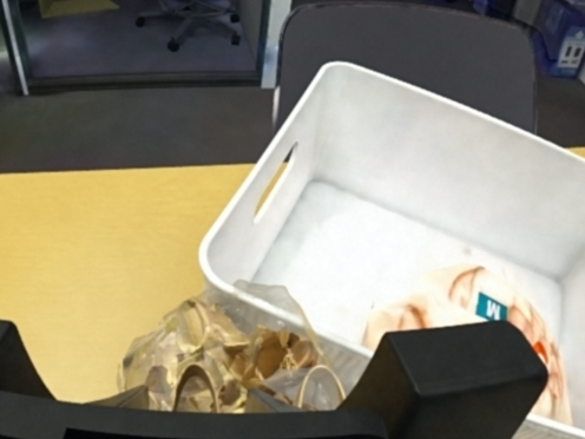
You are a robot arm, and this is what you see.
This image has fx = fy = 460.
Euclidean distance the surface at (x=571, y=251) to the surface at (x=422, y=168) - 0.217 meters.
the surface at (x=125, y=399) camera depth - 0.110 meters.
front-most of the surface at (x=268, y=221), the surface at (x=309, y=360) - The surface at (x=309, y=360).
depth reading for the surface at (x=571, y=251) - 0.487 meters.
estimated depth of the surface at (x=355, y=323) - 0.442 meters.
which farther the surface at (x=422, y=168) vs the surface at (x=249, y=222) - The surface at (x=422, y=168).
